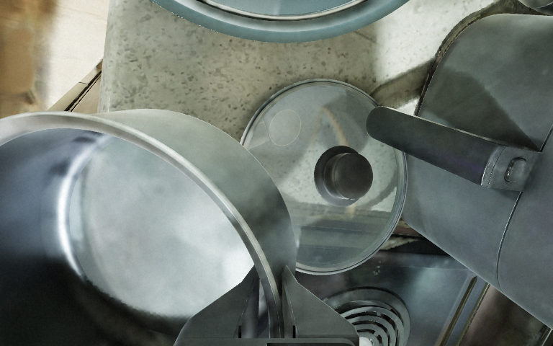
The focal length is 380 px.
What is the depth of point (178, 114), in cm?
22.4
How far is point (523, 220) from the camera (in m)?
0.297
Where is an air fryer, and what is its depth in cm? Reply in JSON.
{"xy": [499, 125], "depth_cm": 32.1}
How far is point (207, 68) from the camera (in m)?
0.343
